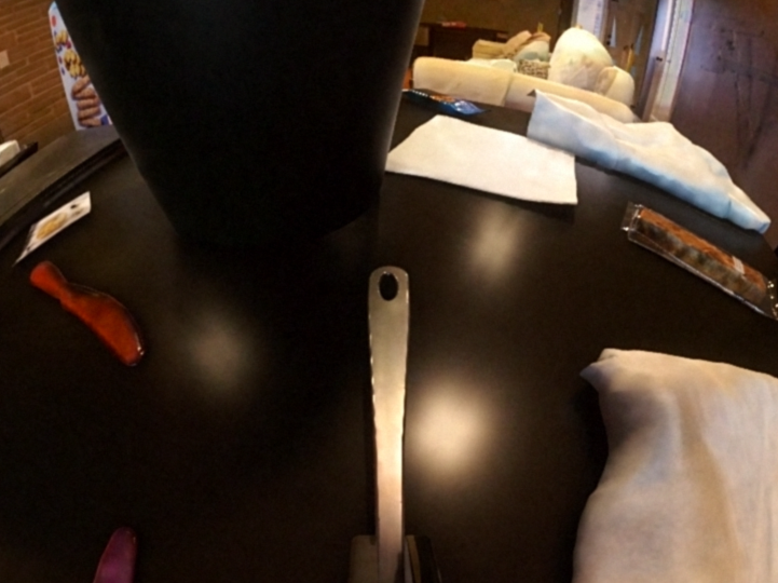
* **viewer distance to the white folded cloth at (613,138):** 0.303 meters
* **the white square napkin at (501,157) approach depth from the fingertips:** 0.223 meters
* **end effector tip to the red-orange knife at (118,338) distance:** 0.167 meters
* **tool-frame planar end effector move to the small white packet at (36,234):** left 0.335 meters; up 0.140 meters
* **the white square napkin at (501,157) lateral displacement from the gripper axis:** right 0.113 meters
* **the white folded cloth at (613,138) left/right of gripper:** right
